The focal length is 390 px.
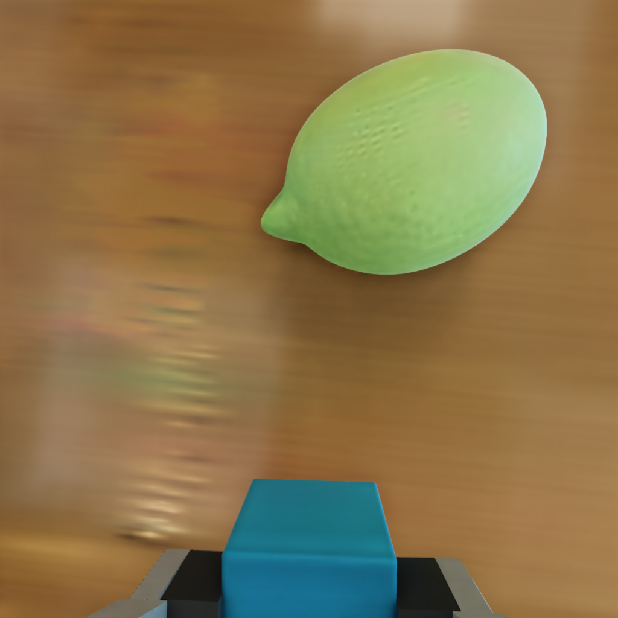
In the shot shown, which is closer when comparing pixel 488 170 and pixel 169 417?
pixel 488 170

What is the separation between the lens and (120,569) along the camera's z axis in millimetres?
123

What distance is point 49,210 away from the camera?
4.68 inches

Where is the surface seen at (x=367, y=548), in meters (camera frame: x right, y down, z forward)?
(0.010, 0.040, 0.065)

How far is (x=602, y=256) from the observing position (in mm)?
112

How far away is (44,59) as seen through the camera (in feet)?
0.384

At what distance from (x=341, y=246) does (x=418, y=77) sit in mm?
34

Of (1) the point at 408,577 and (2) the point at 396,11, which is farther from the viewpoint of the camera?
(2) the point at 396,11

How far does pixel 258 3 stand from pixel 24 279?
4.31 inches

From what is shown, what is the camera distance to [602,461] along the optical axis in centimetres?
11.5

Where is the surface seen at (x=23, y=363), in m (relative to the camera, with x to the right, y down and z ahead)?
(-0.090, 0.017, 0.121)

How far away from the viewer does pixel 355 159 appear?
0.233ft

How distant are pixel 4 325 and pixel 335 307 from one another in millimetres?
104

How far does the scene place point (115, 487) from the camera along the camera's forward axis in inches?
4.80

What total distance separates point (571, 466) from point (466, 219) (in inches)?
3.53

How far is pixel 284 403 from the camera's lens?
118 millimetres
